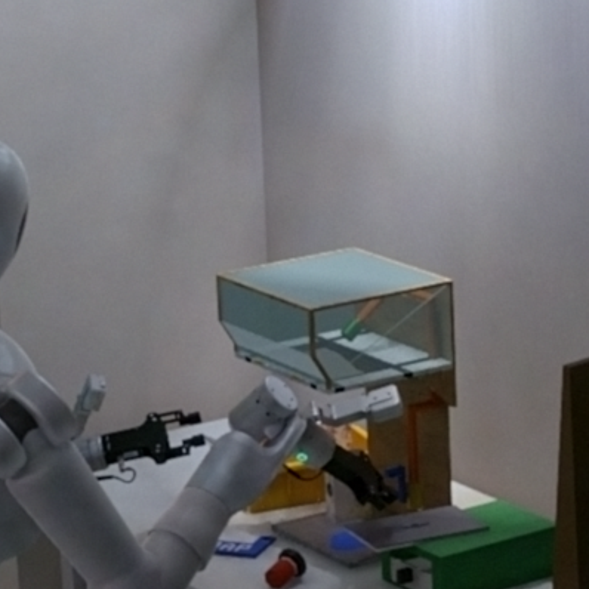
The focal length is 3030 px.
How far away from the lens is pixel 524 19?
4391mm

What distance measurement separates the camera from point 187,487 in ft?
13.303

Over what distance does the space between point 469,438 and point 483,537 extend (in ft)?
1.482

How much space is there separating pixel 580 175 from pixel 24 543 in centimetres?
96.1

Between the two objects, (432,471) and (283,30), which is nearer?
(432,471)

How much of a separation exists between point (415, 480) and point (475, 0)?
2.349 ft

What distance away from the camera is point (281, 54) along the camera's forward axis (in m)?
4.986

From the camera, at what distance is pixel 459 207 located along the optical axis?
15.142 feet

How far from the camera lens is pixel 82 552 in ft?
12.834

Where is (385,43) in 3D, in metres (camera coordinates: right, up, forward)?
(0.142, 0.391, 4.715)

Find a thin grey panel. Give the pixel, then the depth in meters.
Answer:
[406,529], 4.291 meters

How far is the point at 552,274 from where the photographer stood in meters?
4.436

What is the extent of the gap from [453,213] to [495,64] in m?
0.274

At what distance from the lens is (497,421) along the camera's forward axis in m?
4.622

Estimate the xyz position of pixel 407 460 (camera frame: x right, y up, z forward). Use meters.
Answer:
(0.169, -0.249, 4.527)

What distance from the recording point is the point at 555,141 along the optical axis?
4.375 m

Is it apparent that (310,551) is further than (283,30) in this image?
No
